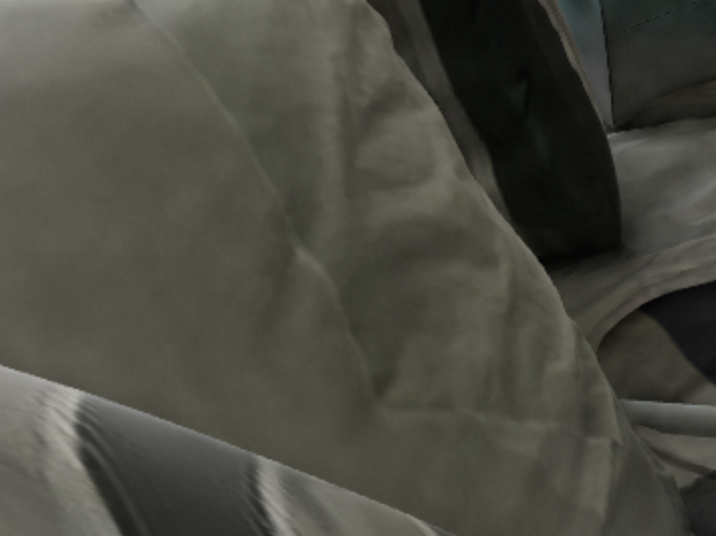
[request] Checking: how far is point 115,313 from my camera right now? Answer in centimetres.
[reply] 101.6 centimetres
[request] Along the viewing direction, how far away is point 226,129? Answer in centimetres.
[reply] 109.0 centimetres
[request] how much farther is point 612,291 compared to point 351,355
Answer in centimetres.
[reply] 34.7 centimetres
